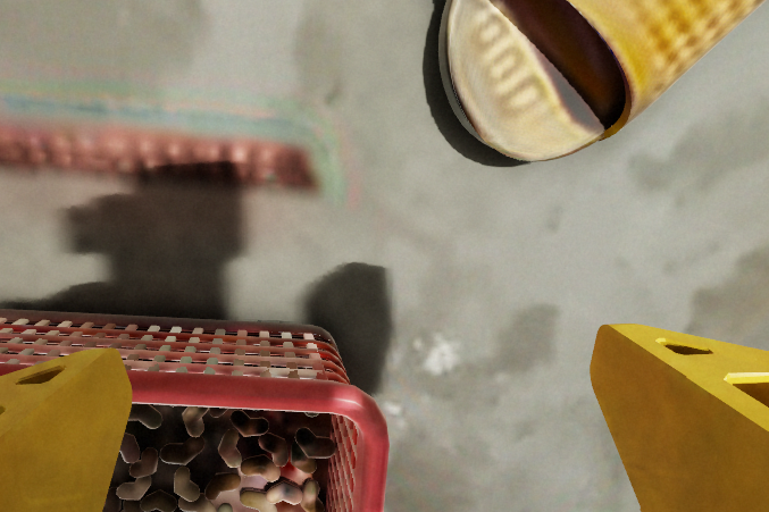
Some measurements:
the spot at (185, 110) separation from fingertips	155 mm
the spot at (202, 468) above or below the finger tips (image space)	below
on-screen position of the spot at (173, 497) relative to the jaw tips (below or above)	below
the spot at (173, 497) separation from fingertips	208 mm
